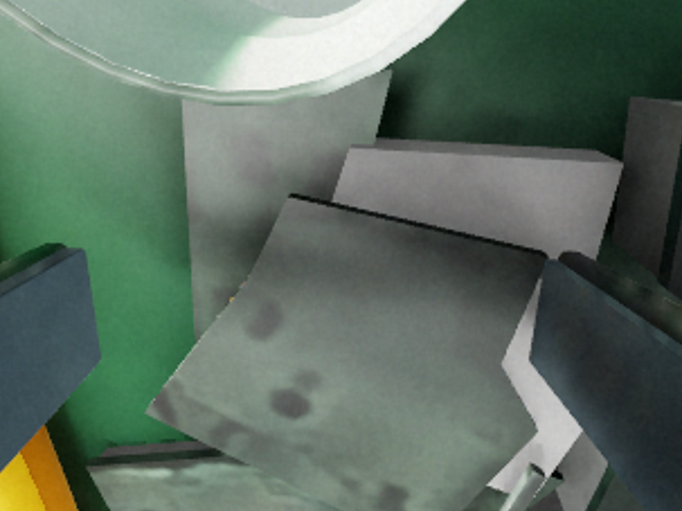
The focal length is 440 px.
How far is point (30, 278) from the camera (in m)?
0.061
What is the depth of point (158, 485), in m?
0.128
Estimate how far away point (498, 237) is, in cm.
8.6
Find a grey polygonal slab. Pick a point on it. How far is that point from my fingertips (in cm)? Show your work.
Where the fingertips would meet: at (317, 310), depth ≈ 7.9 cm
Grey polygonal slab: at (388, 413), depth ≈ 10.2 cm
Forward = object depth - fingertip depth = 10.2 - 7.9 = 2.3 cm
Right of the fingertips ≈ 1.5 cm
Down from the fingertips ≈ 2.8 cm
Total distance = sqrt(forward^2 + right^2 + down^2) = sqrt(2.3^2 + 1.5^2 + 2.8^2) = 3.9 cm
